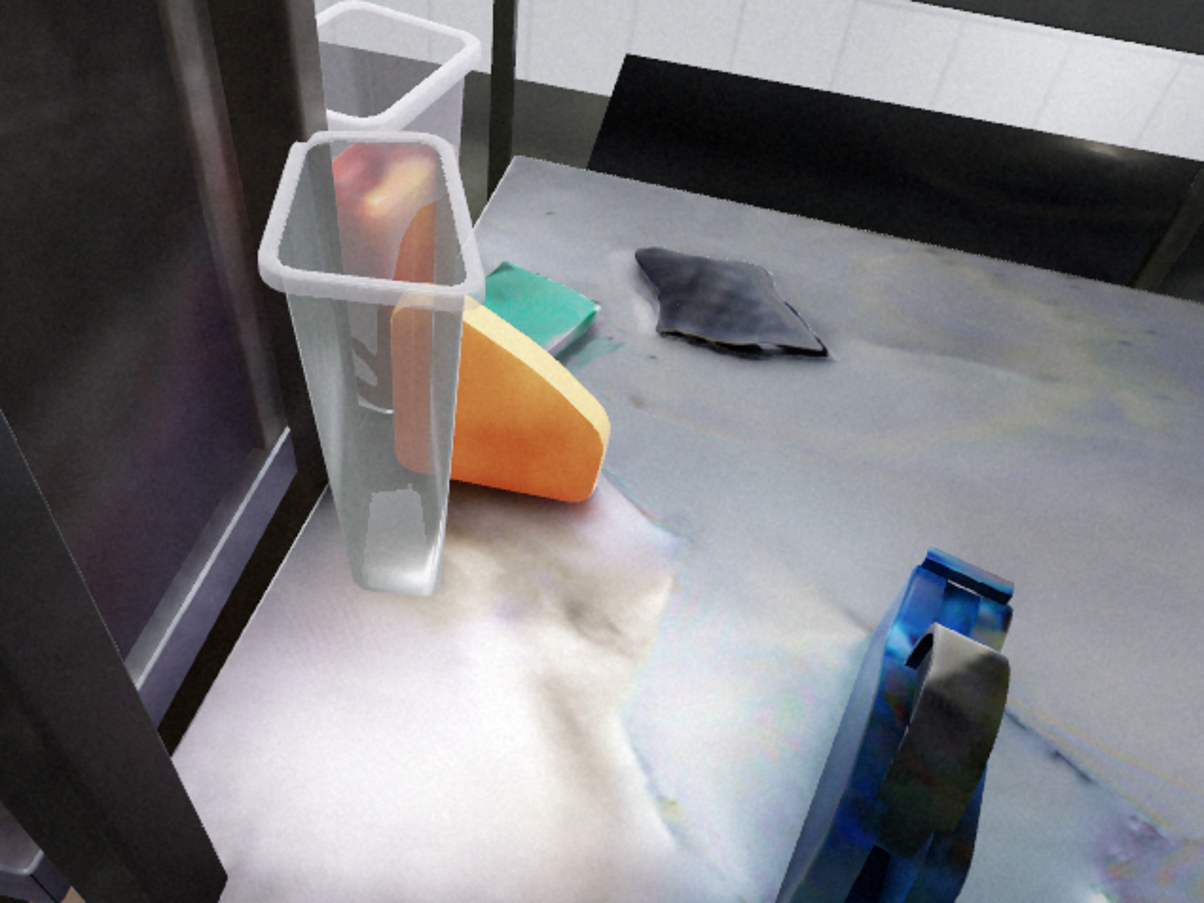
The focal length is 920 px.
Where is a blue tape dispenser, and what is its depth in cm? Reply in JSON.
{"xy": [935, 719], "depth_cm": 37.9}
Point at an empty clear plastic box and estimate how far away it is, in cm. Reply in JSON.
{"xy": [368, 300], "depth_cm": 36.5}
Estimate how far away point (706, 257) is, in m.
0.812
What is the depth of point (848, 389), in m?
0.727
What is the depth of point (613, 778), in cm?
48.3
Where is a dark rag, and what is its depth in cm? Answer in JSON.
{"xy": [723, 315], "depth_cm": 75.4}
